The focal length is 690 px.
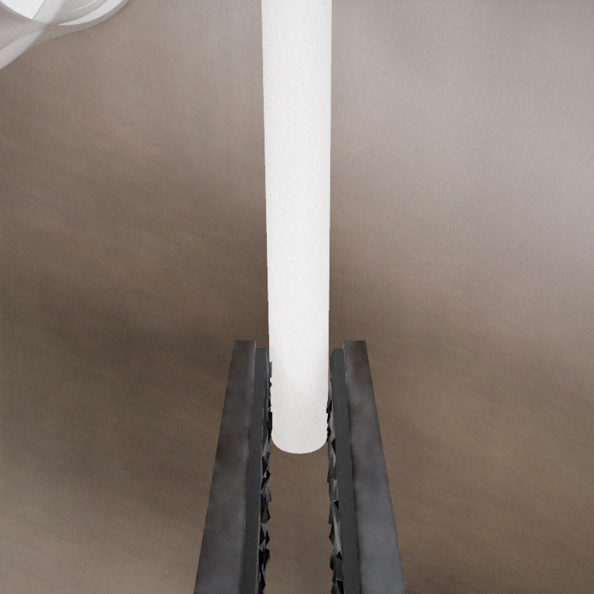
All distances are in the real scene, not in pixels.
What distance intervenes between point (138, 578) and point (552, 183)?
0.246 metres

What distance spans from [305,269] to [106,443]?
199 mm

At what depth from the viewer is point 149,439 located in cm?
28.8

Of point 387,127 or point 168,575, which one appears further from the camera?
point 168,575

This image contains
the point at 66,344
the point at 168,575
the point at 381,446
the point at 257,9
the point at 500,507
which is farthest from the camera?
the point at 168,575

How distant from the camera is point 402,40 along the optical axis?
225mm

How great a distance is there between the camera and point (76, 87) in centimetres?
23.5

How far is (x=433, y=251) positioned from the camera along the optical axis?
252 millimetres

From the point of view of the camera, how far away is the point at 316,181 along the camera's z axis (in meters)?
0.116

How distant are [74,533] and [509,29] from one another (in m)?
0.269

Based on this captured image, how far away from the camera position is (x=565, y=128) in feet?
0.768

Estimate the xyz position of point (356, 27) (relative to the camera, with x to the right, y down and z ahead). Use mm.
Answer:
(20, -88, 224)

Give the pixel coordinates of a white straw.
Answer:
[291, 44]

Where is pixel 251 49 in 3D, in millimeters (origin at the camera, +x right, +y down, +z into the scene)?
(-15, -82, 228)

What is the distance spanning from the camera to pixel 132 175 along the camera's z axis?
0.246 meters

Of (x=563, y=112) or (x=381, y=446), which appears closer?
(x=381, y=446)

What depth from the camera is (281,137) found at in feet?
0.369

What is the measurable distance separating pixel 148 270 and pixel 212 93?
7.0 centimetres
